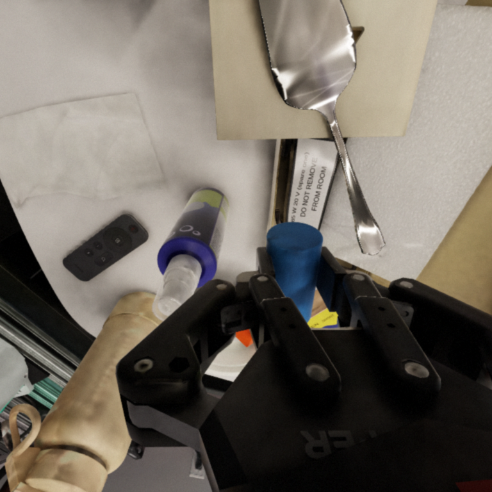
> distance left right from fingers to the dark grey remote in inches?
Left 8.1 in.
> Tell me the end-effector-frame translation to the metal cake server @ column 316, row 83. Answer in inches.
Right 0.7 in, up 3.9 in and forward 1.7 in.
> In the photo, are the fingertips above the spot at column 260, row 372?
Yes.
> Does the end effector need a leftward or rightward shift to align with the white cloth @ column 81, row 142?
Left.
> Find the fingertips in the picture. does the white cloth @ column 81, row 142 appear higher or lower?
Higher.
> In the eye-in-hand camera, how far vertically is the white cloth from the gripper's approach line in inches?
Up 2.3 in.
